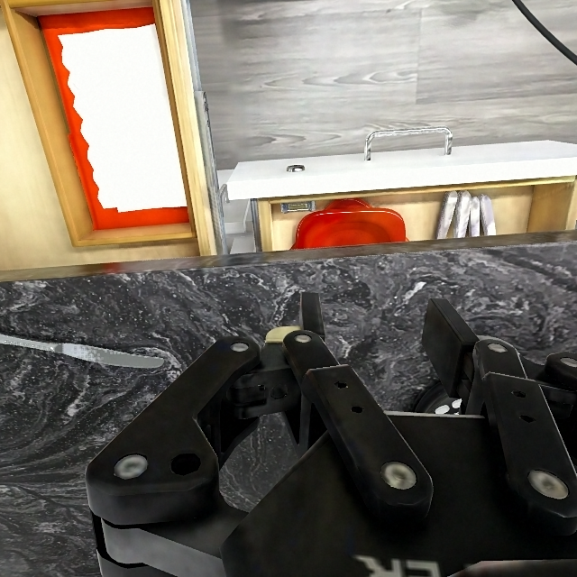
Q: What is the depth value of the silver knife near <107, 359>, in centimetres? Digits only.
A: 47.1
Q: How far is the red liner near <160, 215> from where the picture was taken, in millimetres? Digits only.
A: 551
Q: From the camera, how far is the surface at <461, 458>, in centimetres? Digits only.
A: 8.5
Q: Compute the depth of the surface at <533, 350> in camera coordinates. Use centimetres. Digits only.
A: 49.0
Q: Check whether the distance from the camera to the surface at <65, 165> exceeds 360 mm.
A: Yes
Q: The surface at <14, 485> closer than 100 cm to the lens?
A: Yes
